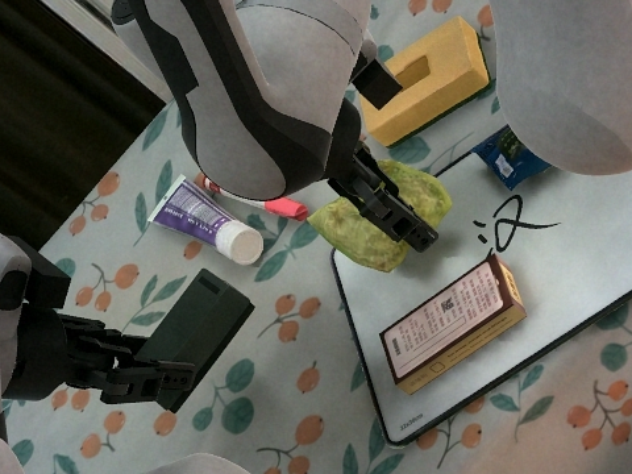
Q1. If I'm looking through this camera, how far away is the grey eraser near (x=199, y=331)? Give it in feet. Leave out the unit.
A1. 5.7

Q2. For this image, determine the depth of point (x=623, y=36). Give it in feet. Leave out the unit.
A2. 3.9

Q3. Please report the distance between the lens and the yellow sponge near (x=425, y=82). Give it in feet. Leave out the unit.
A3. 6.0

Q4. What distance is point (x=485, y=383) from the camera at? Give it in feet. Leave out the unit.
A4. 5.4

